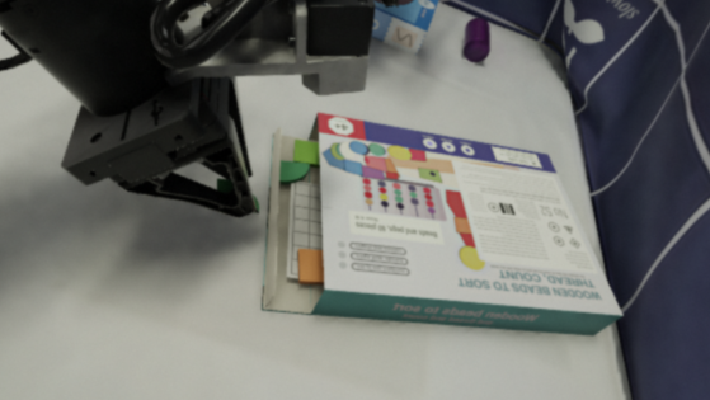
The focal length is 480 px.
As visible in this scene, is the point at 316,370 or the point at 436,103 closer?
the point at 316,370

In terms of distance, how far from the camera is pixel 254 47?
0.711ft

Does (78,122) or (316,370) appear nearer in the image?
(78,122)

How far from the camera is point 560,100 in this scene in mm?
596

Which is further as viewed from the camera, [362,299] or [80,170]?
[362,299]

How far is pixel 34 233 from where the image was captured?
290 millimetres

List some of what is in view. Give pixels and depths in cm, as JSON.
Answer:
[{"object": "purple cylinder", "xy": [480, 46], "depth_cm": 57.5}, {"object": "colorful toy box", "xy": [380, 250], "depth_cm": 31.7}, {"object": "green quarter circle tile", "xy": [290, 175], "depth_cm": 36.9}]

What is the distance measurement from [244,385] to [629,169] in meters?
0.397

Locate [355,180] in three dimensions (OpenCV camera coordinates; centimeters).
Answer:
(0.0, -1.4, 35.3)

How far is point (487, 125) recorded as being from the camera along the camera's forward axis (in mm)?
514

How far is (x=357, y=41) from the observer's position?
0.216 meters

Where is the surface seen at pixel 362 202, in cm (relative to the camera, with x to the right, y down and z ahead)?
(0.5, 0.2, 34.1)

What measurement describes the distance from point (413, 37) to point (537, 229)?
0.279 meters

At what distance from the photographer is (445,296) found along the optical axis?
0.308 metres

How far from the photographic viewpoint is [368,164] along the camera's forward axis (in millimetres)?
370

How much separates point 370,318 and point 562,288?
0.141 metres

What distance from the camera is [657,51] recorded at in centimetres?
48.4

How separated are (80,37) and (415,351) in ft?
0.834
